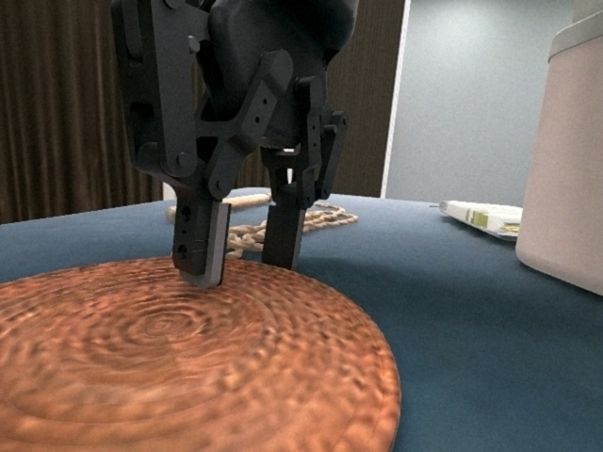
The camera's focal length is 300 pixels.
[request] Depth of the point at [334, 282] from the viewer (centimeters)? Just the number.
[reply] 17.0
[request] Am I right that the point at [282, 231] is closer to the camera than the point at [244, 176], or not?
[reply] yes
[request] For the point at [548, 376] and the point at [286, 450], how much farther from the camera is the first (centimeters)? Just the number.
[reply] 3.8
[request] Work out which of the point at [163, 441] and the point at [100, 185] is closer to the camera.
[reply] point at [163, 441]
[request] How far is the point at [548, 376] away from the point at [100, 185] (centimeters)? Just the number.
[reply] 92.0
